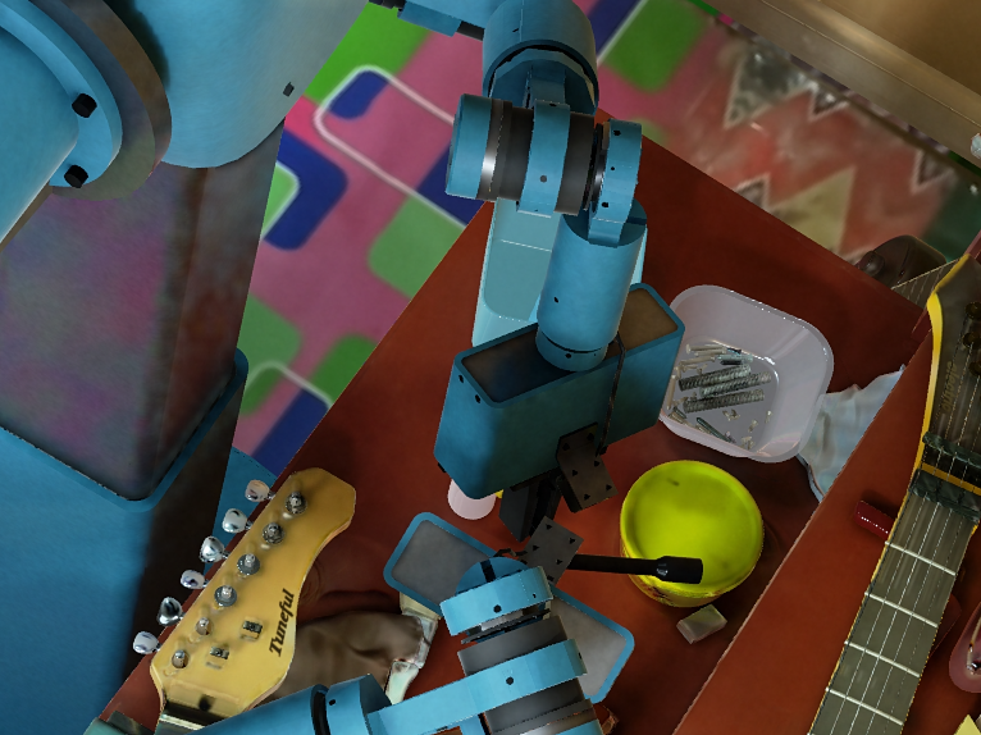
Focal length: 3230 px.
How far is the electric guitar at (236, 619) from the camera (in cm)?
211.4
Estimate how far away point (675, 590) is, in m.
2.086
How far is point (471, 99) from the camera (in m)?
1.755
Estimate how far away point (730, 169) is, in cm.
333.3
